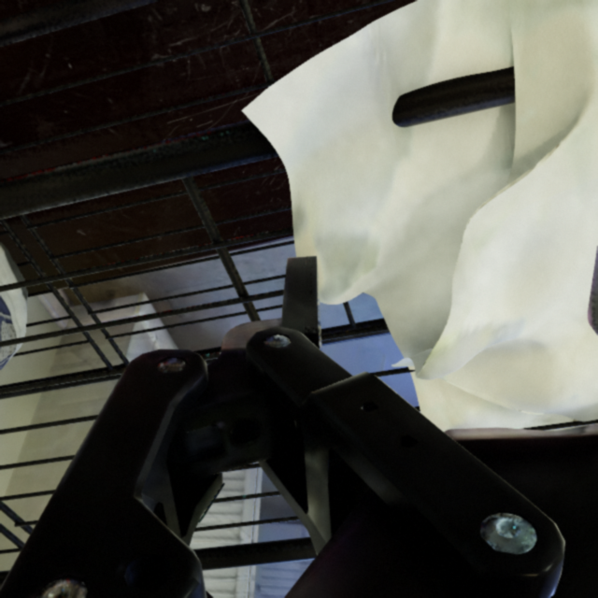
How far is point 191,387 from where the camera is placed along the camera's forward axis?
114mm

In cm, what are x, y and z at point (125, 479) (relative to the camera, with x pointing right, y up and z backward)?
(-2.3, -2.4, -9.4)

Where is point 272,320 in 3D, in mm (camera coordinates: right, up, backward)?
(-5, -5, -143)

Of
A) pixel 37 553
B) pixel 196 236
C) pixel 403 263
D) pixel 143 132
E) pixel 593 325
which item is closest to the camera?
pixel 37 553

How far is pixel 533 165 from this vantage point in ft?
0.65

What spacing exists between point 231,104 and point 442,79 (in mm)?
386

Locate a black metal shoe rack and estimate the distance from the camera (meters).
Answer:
(147, 162), 0.226 meters

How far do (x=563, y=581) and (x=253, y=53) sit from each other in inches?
20.20

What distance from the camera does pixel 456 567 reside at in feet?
0.25

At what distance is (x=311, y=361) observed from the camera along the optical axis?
11.6 centimetres

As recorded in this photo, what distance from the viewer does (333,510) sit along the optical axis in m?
0.11

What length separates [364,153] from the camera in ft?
0.69

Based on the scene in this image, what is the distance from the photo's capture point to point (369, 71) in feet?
0.64

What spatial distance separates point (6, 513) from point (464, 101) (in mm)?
351

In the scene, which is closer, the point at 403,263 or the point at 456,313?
the point at 456,313

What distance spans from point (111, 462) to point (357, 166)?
0.455 feet

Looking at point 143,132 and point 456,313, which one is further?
point 143,132

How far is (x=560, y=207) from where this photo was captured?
0.689ft
